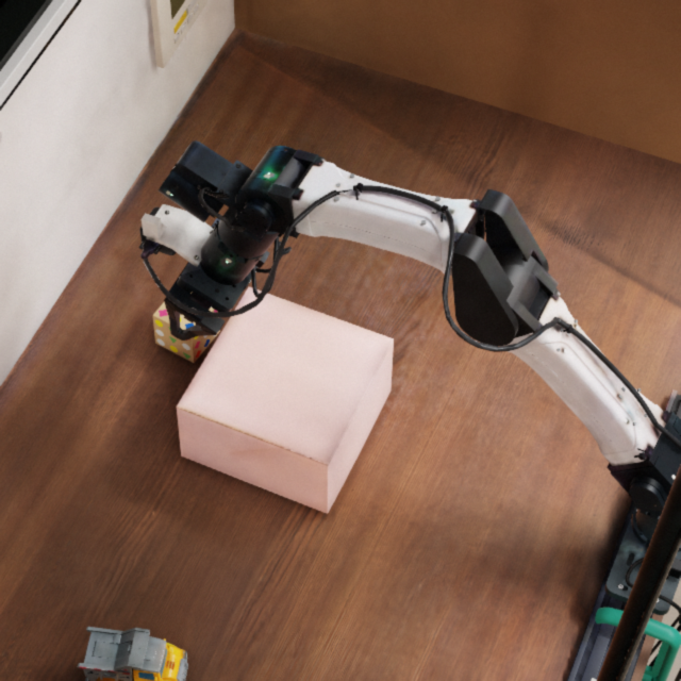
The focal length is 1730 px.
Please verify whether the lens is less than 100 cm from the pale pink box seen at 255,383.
No.

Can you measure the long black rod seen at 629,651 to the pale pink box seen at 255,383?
54 cm.

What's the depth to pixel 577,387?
171 cm.

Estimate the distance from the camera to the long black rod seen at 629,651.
156 cm.

